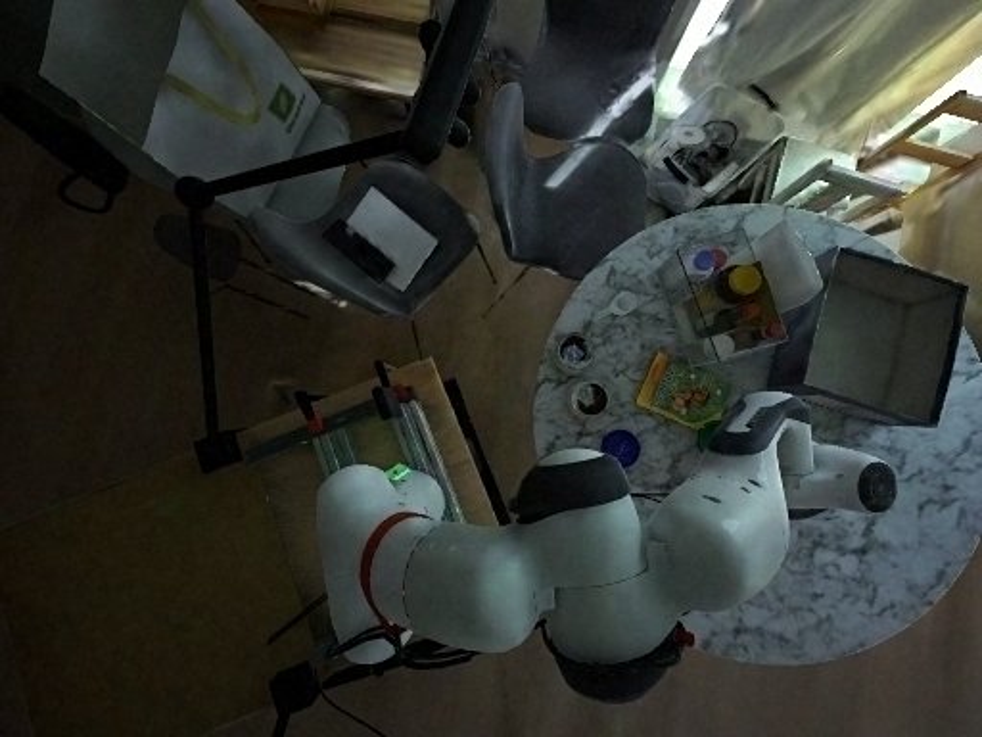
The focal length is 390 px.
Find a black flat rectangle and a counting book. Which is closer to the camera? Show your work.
Black flat rectangle: pixel (359, 246), depth: about 121.9 cm
Counting book: pixel (679, 390), depth: about 88.8 cm
Compare the depths: 88.8 < 121.9
Closer to the camera: counting book
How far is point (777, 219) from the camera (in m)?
0.933
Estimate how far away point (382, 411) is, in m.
0.783
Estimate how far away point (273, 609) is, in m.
0.895
